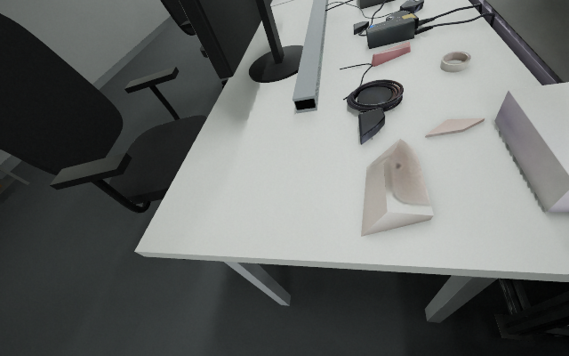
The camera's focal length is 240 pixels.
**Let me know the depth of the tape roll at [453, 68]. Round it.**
19 inches

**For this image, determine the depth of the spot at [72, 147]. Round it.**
37 inches

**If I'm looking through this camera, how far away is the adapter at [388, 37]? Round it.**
24 inches

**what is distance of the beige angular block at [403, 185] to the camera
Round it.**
13 inches

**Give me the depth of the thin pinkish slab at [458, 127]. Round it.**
16 inches

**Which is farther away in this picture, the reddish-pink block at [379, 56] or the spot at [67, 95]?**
The spot at [67, 95]

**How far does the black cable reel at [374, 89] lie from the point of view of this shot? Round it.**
20 inches

